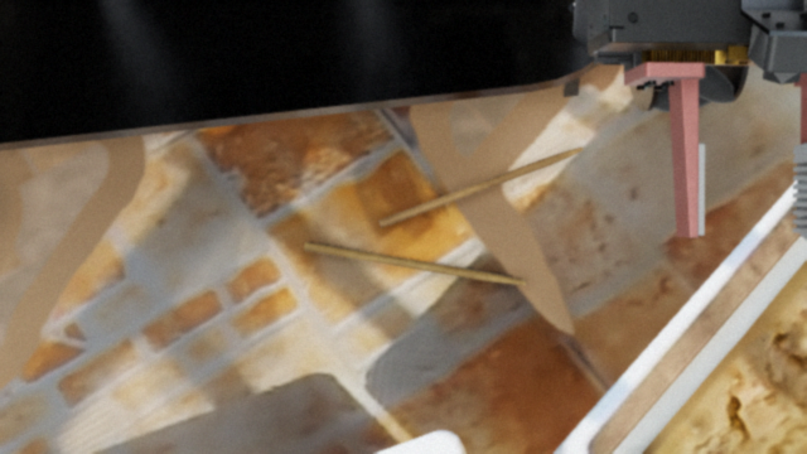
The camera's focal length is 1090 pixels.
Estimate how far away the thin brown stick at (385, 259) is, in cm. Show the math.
Actual size ≈ 16.8 cm
Edge pixels: (303, 246), (525, 283)
Size in pixels = sqrt((525 - 303)^2 + (283 - 246)^2) = 225 px
Distance from the camera = focal length * actual size / size in pixels = 1090 * 16.8 / 225 = 81.4 cm
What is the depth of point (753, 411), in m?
0.63
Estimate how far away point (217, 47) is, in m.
0.75
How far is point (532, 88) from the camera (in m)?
0.72
